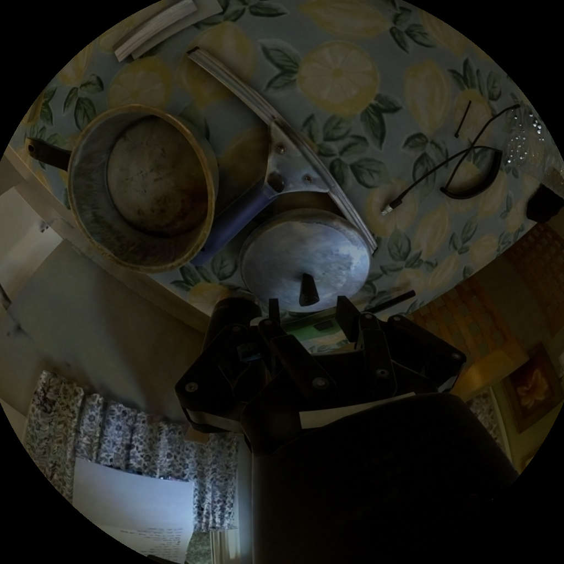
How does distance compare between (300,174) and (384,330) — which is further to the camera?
(300,174)

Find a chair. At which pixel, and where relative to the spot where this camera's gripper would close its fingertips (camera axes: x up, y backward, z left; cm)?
(516, 265), offset (9.7, -35.6, -104.9)

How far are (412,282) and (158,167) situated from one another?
38.6 cm

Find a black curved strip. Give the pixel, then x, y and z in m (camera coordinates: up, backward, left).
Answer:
[492, 172], at (0.149, -0.154, -0.285)

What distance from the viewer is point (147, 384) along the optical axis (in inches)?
36.97

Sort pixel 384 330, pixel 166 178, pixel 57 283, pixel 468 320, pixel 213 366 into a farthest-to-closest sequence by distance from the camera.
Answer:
pixel 57 283, pixel 468 320, pixel 166 178, pixel 384 330, pixel 213 366

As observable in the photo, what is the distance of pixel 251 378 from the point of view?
0.204 m

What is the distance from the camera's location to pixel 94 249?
3.258 ft

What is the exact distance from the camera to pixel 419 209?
215mm

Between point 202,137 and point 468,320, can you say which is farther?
point 468,320

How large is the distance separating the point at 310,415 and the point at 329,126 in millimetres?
214

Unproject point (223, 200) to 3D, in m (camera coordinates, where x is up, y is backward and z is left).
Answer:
(0.086, -0.205, 0.062)

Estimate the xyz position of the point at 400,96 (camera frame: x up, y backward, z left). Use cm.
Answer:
(18.1, -12.6, -11.5)

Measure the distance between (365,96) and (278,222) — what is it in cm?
15.5

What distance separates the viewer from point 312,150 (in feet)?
0.552

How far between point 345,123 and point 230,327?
20.0 cm

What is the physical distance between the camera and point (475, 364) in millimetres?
361

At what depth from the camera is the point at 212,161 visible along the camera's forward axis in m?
0.158

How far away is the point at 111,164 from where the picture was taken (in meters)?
0.154

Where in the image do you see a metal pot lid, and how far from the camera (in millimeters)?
(315, 245), 207 millimeters
